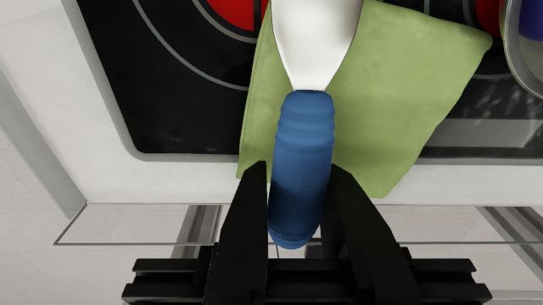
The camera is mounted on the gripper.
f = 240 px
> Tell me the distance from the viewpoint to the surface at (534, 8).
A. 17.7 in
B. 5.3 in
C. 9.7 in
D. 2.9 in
D
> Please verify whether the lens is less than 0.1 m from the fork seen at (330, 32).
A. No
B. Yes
B
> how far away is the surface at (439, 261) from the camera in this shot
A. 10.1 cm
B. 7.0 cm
B
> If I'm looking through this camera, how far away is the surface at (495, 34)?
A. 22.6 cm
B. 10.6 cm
B
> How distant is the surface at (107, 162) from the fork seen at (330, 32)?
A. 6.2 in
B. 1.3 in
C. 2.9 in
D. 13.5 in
A
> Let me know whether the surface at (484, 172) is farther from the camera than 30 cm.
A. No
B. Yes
A
